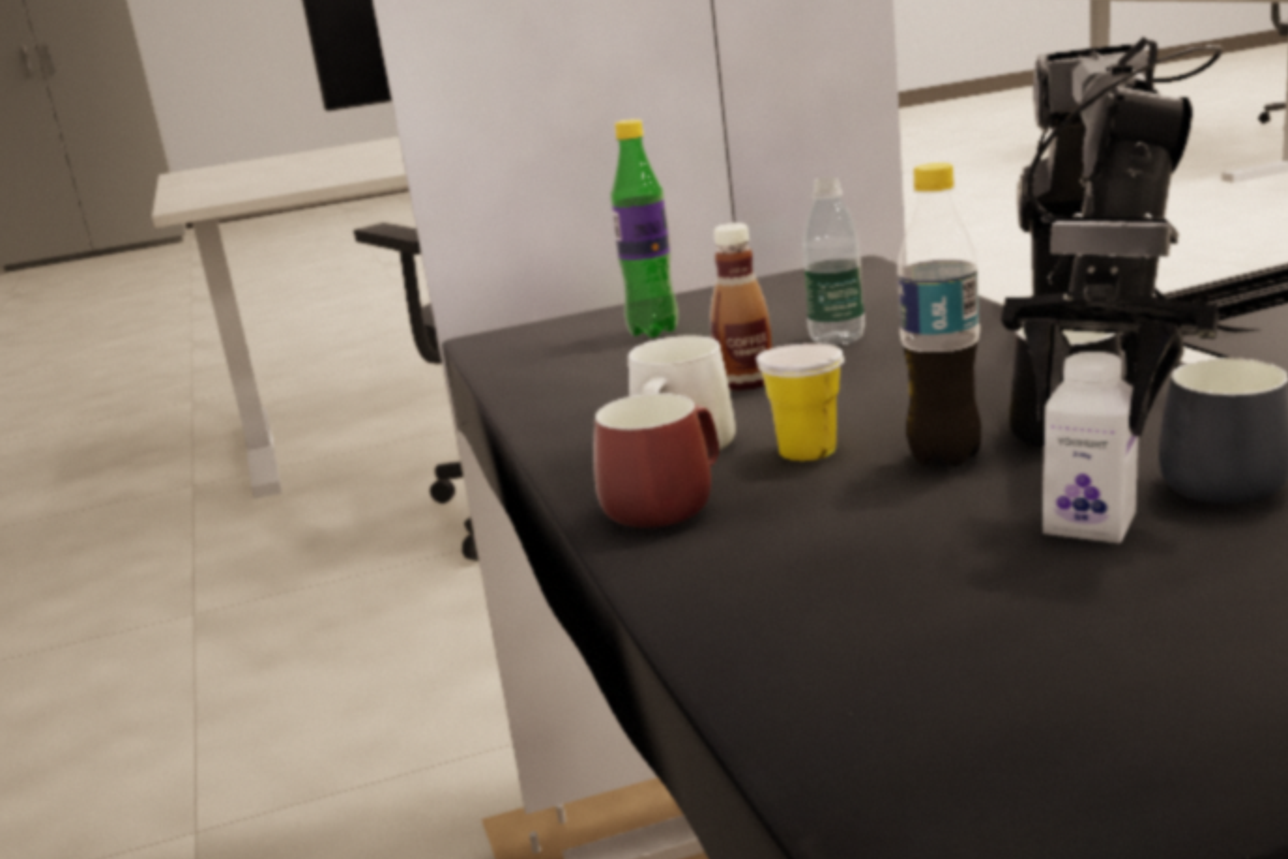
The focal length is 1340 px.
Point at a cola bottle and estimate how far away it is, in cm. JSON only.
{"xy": [940, 231], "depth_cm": 103.2}
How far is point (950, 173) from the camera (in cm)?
102.5
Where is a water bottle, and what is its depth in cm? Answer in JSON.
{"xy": [847, 322], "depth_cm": 143.5}
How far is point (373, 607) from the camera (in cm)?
269.5
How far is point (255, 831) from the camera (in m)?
2.03
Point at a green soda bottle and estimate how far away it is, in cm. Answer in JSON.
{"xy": [635, 247], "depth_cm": 151.3}
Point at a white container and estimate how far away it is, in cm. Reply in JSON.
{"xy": [1075, 433], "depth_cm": 92.6}
